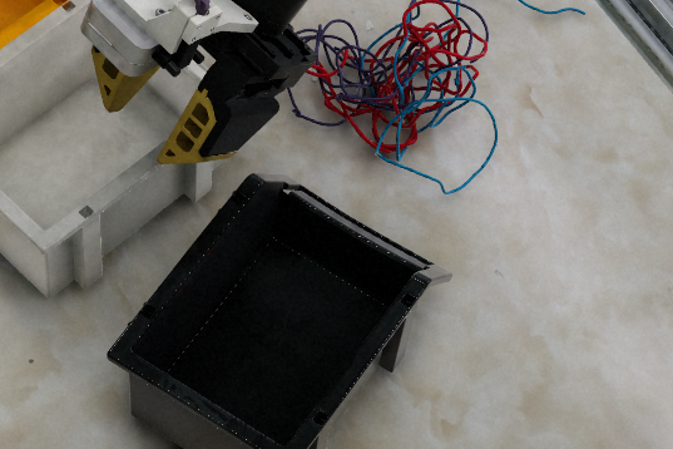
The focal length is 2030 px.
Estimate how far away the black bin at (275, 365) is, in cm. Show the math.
Physical span ≈ 12.4 cm
Opposite edges: (178, 263), (358, 391)
Span in pixels = sqrt((358 - 178)^2 + (391 - 263)^2) = 221 px
Depth = focal length * physical span / span in pixels = 2030 * 12.4 / 221 = 113.9 cm
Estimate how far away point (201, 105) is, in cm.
109.0
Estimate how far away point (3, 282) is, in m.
1.196
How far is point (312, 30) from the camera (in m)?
1.264
